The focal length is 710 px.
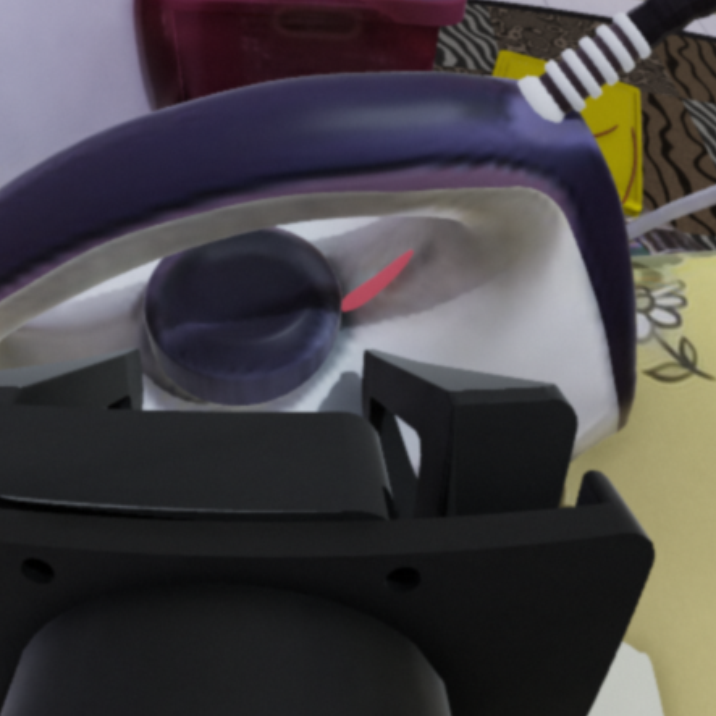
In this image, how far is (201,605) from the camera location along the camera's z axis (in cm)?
7.1

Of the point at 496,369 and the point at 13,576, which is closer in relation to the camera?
the point at 13,576

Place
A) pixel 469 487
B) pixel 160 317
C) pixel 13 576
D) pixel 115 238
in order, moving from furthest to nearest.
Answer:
pixel 160 317 > pixel 115 238 > pixel 469 487 > pixel 13 576

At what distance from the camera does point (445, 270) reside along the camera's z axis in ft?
0.603

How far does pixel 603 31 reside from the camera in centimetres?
13.9

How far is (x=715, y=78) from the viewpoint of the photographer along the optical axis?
1344 millimetres

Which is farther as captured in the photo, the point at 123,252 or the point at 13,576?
the point at 123,252

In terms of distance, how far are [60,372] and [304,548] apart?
64 mm

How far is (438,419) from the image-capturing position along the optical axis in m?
0.108

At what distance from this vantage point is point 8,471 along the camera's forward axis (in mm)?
84

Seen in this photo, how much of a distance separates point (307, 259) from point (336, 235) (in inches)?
1.10

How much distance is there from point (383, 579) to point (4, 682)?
0.173 ft

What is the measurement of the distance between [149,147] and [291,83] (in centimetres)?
3.2

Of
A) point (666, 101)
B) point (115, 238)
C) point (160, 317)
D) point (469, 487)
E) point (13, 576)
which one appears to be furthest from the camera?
point (666, 101)

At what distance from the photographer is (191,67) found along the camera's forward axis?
872mm

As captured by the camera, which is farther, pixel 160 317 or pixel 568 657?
pixel 160 317

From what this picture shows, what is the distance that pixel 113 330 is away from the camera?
0.628 ft

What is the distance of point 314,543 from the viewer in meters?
0.075

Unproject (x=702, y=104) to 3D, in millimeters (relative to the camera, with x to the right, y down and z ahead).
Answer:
(714, -484, 1273)

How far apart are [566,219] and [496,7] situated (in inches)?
58.55

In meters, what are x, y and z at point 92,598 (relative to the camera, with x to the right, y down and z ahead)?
(-0.029, 0.028, 0.074)

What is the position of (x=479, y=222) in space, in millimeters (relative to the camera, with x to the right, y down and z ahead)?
(28, -30, 159)

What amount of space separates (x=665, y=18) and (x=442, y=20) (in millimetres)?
717
